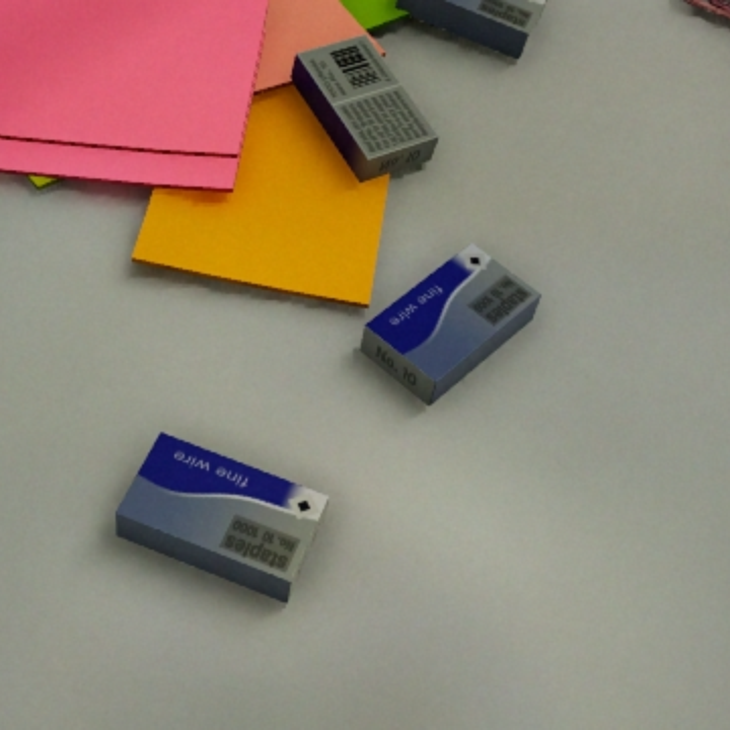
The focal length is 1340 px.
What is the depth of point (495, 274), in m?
0.422
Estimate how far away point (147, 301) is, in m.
0.421
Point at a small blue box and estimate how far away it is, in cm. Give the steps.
Pixel: (254, 528)
Endpoints: (133, 480), (310, 550)
Span in the image = √((310 − 133)² + (550 − 480)²) = 190 px
True span ≈ 5.2 cm
Distance = focal length × true span / span in the image = 1340 × 5.2 / 190 = 36.7 cm
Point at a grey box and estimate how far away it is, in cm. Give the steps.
Pixel: (355, 102)
Endpoints: (323, 46), (405, 168)
Span in the image = √((405 − 323)² + (168 − 46)²) = 147 px
True span ≈ 5.3 cm
Distance = focal length × true span / span in the image = 1340 × 5.3 / 147 = 48.3 cm
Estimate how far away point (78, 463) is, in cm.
38.4
